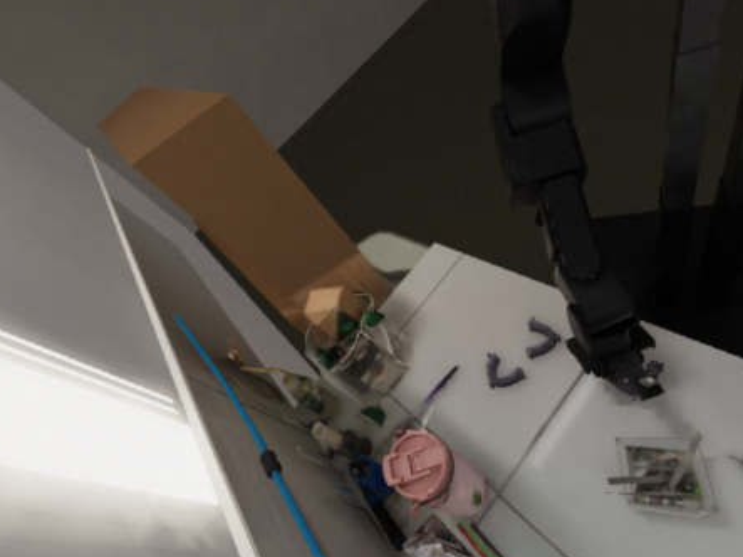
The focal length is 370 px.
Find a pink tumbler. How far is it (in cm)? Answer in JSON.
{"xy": [455, 499], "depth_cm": 54.1}
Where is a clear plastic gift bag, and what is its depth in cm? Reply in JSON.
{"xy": [373, 351], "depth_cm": 77.1}
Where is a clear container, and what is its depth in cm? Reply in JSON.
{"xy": [686, 502], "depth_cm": 50.8}
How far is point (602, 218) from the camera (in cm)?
120.0
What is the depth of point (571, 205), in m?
0.51
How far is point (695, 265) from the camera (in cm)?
99.1
